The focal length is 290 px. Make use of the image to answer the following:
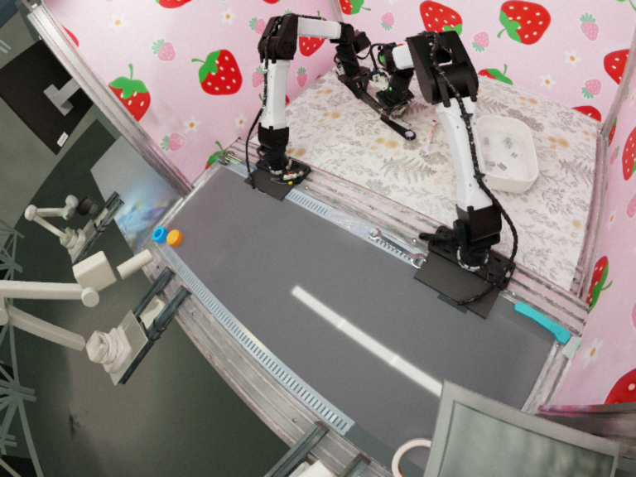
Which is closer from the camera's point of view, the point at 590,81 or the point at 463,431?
the point at 463,431

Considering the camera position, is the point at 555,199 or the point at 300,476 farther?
the point at 555,199

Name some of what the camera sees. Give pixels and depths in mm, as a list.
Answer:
- translucent plastic pack (361,230): 689 mm
- plastic tray (518,177): 641 mm
- silver wrench (418,256): 615 mm
- black stapler (402,127): 838 mm

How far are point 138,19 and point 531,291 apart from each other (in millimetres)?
1246

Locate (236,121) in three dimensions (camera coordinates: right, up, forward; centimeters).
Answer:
(-31.3, 44.9, 103.3)

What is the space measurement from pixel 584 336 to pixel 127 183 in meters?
1.79

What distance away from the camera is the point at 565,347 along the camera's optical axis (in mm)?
413

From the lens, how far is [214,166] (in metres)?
1.03

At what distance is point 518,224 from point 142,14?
1.18m

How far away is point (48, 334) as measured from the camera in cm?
47.9

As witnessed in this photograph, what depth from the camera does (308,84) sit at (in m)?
1.21

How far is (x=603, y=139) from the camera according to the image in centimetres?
66.0

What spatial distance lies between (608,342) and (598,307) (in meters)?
0.14

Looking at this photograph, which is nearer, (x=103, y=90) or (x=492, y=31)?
(x=103, y=90)

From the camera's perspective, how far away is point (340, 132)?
91.8 centimetres

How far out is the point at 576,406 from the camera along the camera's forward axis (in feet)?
0.84

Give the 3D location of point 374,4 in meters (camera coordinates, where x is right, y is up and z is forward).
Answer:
(0.239, 0.987, 0.944)

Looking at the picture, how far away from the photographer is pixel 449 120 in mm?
424
